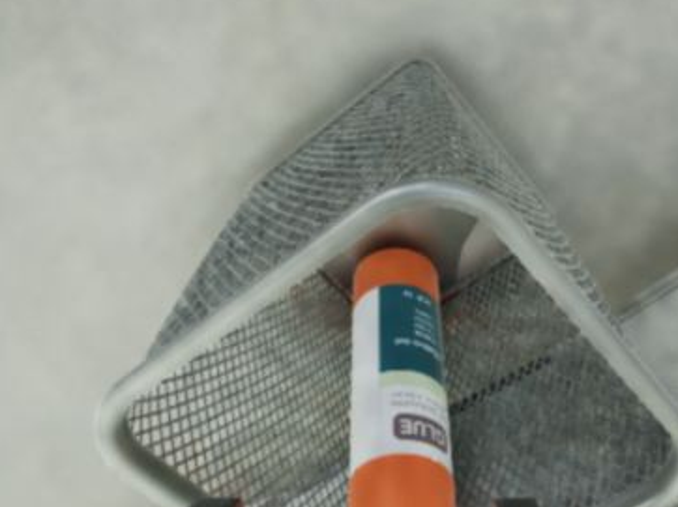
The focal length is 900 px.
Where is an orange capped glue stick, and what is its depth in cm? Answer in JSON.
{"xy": [399, 292], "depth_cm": 26.1}
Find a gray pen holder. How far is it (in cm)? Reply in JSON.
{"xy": [362, 204], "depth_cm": 15.2}
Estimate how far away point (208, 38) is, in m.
0.25
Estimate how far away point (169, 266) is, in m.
0.28
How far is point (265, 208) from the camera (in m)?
0.22
